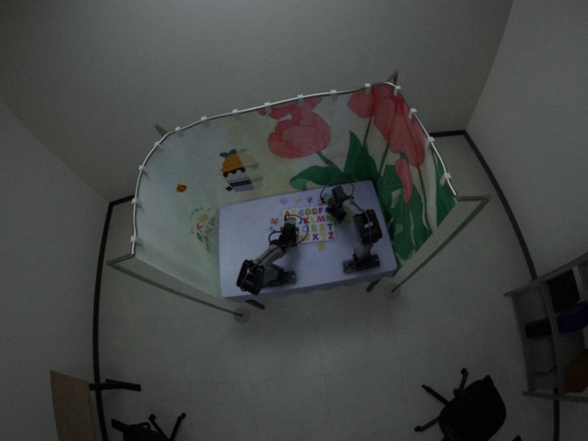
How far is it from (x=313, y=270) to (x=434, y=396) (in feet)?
4.700

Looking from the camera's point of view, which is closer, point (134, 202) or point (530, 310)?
point (134, 202)

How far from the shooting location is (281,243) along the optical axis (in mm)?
1182

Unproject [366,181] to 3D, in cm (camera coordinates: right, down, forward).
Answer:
(45.8, -24.6, 157.1)

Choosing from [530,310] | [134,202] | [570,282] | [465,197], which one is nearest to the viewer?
[465,197]

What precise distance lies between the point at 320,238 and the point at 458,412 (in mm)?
1470

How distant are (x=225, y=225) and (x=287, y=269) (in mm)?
493

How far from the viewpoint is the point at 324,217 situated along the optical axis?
1.495 meters

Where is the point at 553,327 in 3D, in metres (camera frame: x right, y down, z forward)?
(1.913, 0.790, 1.065)

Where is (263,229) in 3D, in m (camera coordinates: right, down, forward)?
(-0.183, 0.053, 1.521)

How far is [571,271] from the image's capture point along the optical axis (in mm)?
1109

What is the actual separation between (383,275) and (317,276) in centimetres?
39.6

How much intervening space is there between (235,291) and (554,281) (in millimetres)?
2251

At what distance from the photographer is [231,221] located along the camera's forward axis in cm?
157.6

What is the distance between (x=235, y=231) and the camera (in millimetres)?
1543

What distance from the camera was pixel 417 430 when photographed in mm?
1340

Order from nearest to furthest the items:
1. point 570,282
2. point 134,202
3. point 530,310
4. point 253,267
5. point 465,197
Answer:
1. point 465,197
2. point 134,202
3. point 253,267
4. point 570,282
5. point 530,310

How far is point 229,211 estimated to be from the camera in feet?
5.289

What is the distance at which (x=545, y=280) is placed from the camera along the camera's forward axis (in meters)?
1.190

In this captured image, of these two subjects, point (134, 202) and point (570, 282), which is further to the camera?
point (570, 282)

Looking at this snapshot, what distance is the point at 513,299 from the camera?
159.3cm

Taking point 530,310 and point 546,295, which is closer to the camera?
point 546,295

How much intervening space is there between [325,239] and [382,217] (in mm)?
360
